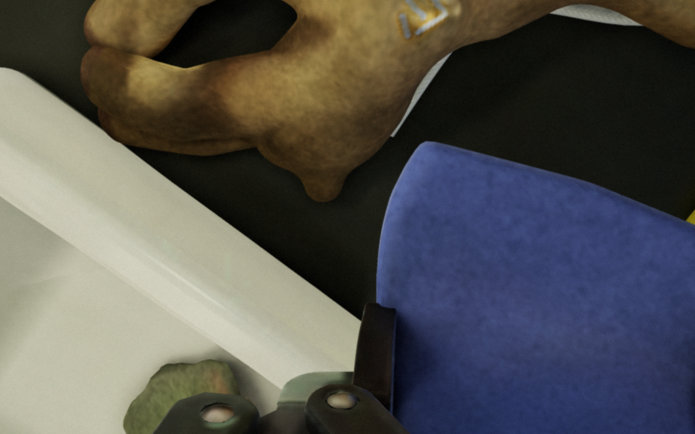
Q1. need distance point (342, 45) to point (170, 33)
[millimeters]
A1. about 73 millimeters

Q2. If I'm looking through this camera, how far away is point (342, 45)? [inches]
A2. about 9.3 inches

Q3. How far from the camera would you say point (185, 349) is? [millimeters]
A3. about 348 millimeters

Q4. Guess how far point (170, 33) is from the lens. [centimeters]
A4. about 27.3 centimeters

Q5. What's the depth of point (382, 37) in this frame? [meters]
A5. about 0.229 meters

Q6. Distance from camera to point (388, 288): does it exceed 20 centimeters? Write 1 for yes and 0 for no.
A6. 0

